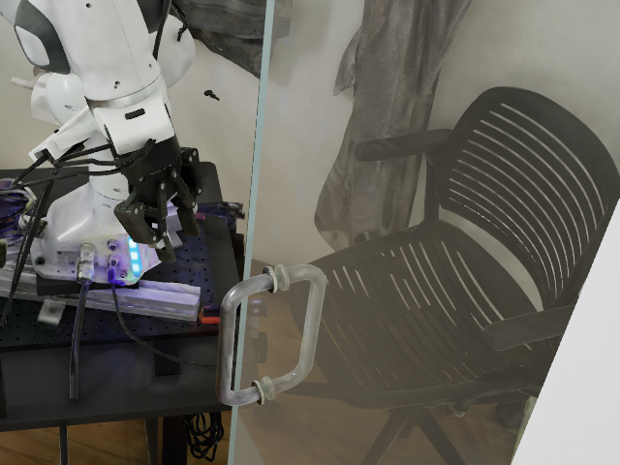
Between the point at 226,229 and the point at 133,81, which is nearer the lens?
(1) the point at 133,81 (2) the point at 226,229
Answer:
(1) the point at 133,81
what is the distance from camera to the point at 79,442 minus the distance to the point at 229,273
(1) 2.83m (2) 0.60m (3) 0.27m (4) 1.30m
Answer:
(2) 0.60m
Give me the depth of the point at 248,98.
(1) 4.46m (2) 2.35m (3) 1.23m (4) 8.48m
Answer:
(2) 2.35m
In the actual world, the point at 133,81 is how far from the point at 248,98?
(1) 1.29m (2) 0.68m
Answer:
(1) 1.29m
